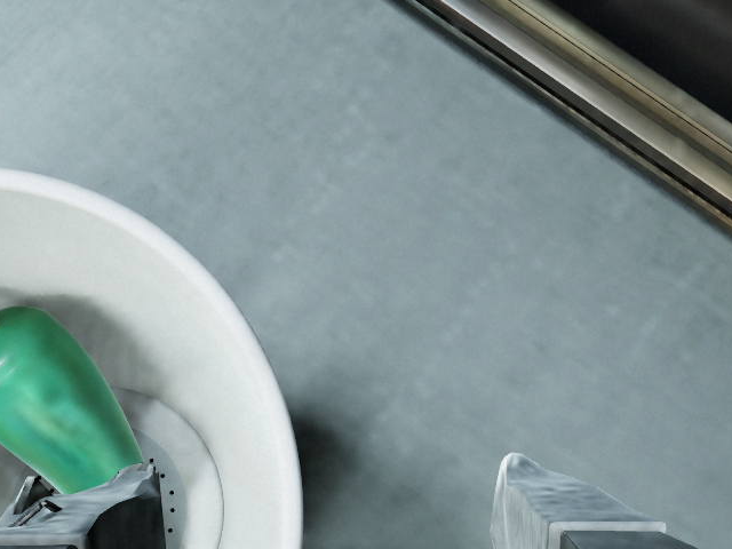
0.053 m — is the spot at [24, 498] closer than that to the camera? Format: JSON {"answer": false}
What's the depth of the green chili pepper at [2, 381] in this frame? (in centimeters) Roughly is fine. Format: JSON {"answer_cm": 22}
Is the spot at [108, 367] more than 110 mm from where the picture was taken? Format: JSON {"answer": true}
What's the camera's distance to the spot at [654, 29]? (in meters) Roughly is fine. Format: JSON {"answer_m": 0.30}
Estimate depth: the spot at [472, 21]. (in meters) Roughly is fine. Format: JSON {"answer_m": 0.29}
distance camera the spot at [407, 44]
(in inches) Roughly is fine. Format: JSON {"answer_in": 12}
